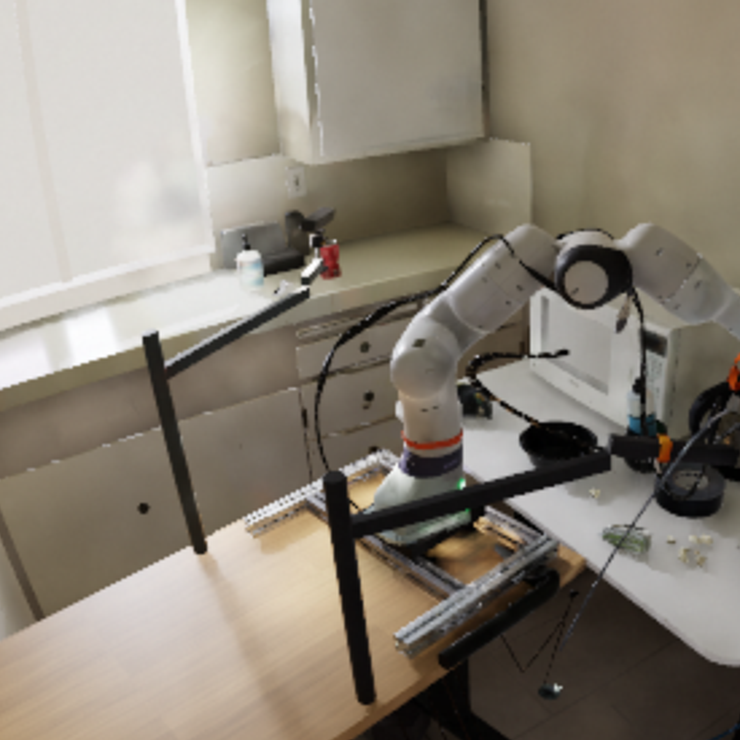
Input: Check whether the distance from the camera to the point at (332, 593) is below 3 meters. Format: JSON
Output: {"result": true}
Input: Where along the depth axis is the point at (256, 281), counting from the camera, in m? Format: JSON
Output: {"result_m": 2.4}
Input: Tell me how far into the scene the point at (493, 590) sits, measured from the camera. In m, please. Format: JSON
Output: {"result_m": 1.3}
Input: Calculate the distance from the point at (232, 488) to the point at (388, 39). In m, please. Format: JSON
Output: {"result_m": 1.5}
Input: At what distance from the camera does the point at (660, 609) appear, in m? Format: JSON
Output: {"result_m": 1.3}
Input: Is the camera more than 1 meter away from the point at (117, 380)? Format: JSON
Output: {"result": true}
